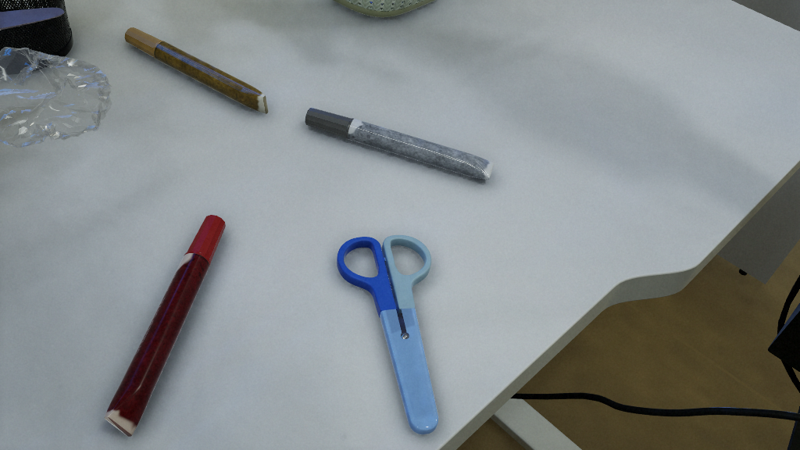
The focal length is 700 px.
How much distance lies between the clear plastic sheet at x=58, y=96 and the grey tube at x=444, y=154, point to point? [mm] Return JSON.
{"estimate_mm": 244}
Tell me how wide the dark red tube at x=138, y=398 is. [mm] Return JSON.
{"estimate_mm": 14}
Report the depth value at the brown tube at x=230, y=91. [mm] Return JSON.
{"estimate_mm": 478}
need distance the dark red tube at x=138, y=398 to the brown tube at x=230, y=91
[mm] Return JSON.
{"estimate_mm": 241}
